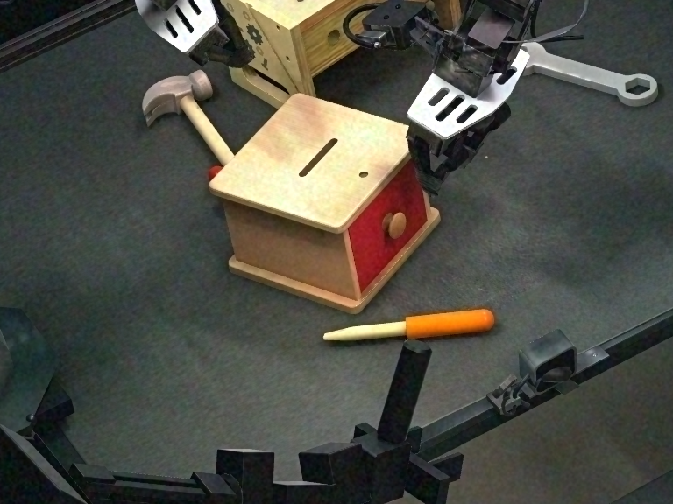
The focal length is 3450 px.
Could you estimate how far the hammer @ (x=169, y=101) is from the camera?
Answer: 3.39 meters
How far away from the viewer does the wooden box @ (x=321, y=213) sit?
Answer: 3.08 meters
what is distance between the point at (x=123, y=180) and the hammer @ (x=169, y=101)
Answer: 0.11 meters
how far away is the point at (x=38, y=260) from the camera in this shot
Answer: 3.26 meters
